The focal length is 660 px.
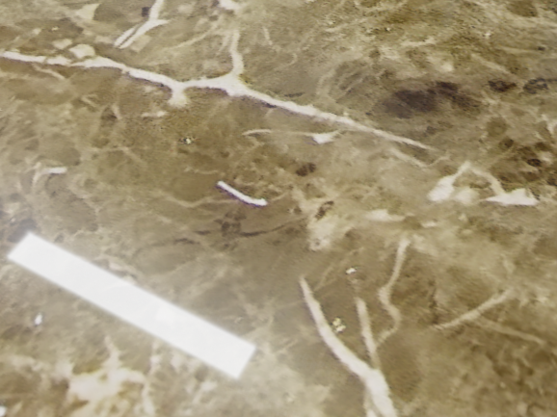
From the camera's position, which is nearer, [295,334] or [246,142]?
[295,334]

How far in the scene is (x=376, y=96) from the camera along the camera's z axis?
32.4 cm

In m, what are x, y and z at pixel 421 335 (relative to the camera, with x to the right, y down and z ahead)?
(0.054, 0.048, 0.247)

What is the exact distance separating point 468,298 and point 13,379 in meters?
0.173

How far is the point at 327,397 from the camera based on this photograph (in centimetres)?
23.4

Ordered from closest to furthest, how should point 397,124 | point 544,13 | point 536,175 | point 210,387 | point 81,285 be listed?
point 210,387 < point 81,285 < point 536,175 < point 397,124 < point 544,13

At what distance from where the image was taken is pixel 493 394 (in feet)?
0.762

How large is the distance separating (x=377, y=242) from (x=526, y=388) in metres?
0.079

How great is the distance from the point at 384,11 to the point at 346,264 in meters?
0.170

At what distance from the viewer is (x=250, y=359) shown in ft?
0.800

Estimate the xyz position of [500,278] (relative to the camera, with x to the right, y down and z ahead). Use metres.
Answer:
(0.088, 0.028, 0.260)

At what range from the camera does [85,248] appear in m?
0.276

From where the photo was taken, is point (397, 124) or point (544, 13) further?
point (544, 13)

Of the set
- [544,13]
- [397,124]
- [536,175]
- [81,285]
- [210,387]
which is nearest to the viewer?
[210,387]

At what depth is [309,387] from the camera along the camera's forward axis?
0.776ft

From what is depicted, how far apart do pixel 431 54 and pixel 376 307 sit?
0.506ft

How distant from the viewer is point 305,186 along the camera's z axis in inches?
11.49

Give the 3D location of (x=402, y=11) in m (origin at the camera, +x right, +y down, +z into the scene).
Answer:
(0.070, -0.111, 0.365)

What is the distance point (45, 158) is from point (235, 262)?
10.9 cm

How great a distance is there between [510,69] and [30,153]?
0.792 feet

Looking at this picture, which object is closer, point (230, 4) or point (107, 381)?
point (107, 381)

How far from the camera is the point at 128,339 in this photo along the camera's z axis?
0.251m

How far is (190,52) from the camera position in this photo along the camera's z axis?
350 mm
